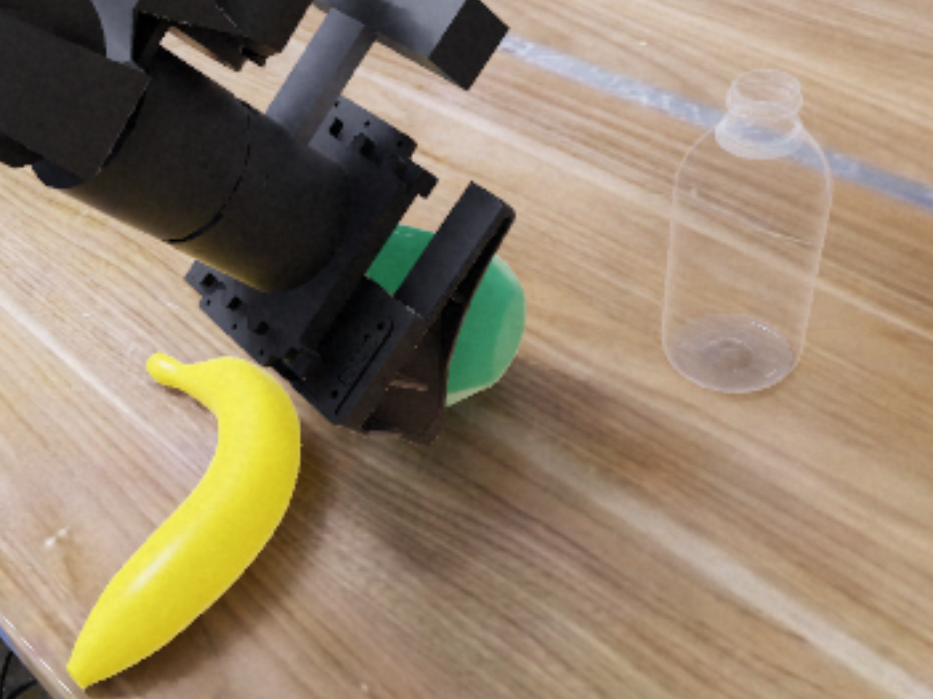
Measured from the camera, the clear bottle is 492 millimetres away.
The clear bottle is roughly 59 millimetres across.
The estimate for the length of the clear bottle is 137 millimetres.
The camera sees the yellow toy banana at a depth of 469 millimetres.
